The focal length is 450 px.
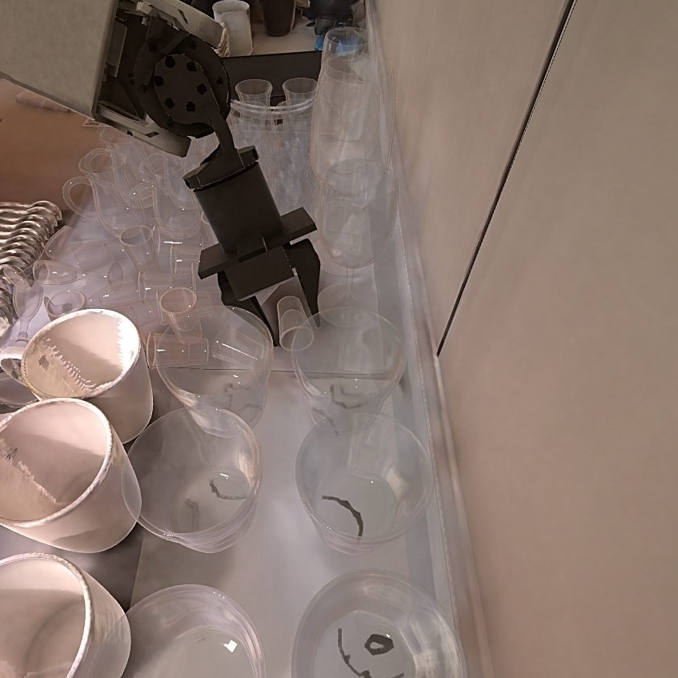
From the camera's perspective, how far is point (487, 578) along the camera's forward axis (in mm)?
274

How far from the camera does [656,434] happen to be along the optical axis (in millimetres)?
147

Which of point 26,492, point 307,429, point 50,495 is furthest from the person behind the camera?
point 307,429

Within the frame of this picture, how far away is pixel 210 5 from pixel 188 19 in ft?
2.26

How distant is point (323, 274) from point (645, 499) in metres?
0.40

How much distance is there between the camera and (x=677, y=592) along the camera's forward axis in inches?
5.33

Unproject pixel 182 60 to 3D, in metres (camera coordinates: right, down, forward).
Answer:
(-0.101, -0.178, 0.292)

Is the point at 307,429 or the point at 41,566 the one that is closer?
the point at 41,566

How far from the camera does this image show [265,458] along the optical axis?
373 mm

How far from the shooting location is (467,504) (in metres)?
0.31

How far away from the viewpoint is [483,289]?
300 millimetres

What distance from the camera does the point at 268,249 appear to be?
365mm

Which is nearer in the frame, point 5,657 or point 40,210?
point 5,657

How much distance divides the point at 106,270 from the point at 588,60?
47.3 cm

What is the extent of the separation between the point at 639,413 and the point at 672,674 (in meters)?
0.08

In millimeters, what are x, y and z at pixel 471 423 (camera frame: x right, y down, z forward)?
(89, 58, 311)

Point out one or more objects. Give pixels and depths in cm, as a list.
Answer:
- glass tumbler [352,511]: 33.9 cm

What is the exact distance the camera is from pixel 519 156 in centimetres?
25.4
